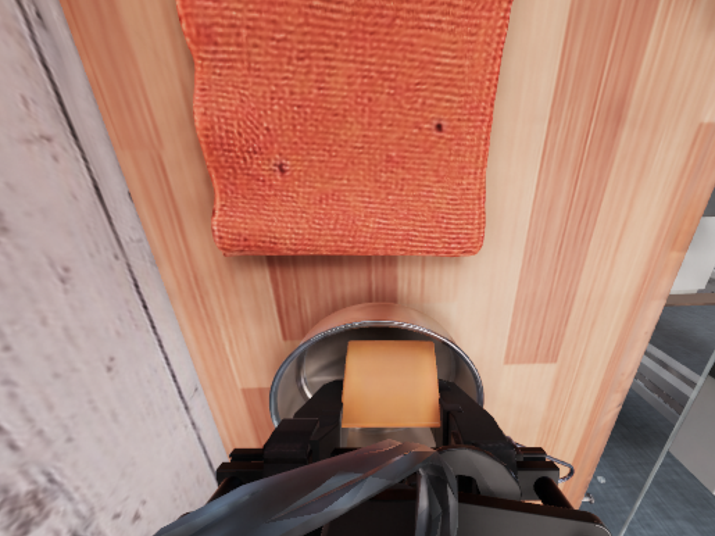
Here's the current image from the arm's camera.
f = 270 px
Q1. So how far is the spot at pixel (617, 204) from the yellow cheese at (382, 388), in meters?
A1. 0.130 m

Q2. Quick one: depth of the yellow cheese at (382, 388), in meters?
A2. 0.103 m

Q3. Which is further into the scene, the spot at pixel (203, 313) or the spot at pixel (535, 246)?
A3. the spot at pixel (203, 313)

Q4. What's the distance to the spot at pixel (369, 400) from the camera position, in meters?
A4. 0.101 m

